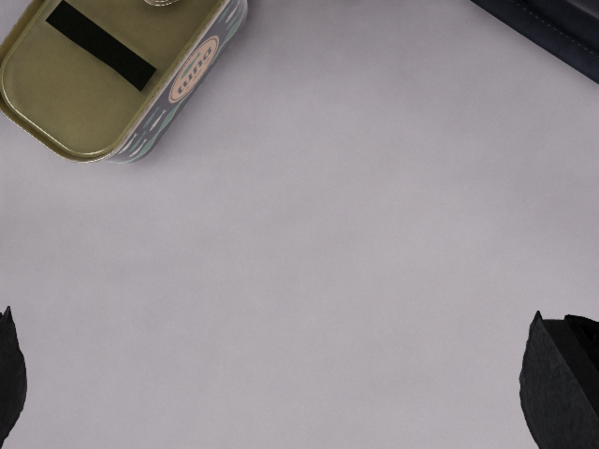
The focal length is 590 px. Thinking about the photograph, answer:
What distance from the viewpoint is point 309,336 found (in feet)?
0.865

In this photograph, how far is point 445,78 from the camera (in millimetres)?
257

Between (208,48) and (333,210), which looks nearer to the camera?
(208,48)

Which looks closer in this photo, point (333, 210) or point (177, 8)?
point (177, 8)

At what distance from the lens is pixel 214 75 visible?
0.259 meters

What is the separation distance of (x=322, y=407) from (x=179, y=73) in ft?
0.510

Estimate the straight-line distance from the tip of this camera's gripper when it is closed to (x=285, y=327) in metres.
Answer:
0.151

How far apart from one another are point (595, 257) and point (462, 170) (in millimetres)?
70

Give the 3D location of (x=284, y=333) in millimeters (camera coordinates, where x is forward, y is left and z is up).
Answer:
(264, 6, -49)

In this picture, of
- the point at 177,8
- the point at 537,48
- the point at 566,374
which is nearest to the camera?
the point at 566,374

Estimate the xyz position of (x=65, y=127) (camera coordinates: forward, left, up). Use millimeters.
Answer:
(214, 85, 35)

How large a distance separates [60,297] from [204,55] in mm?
126

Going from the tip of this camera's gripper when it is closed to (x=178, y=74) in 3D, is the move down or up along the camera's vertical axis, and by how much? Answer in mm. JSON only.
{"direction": "up", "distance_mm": 81}

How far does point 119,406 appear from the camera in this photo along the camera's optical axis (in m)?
0.267

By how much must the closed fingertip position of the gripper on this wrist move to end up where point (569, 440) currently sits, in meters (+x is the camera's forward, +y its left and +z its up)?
(-0.019, -0.048, -0.010)

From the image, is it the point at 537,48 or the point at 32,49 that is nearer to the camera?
the point at 32,49

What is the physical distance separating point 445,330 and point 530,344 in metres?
0.156

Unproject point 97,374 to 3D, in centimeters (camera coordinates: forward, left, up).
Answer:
(26.6, 9.1, -6.8)

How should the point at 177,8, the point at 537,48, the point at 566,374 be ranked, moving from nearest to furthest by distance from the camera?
the point at 566,374 < the point at 177,8 < the point at 537,48

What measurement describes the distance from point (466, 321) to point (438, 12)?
135 mm

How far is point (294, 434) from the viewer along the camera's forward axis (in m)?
0.266

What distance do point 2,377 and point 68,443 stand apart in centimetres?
18.5

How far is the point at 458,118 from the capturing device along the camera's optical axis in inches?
10.14

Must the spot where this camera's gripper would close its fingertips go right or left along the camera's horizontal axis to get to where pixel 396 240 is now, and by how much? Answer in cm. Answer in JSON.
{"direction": "right", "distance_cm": 4.8}

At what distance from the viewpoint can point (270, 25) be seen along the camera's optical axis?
0.844 ft

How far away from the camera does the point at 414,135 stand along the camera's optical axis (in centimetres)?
25.8

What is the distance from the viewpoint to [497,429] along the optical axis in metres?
0.264
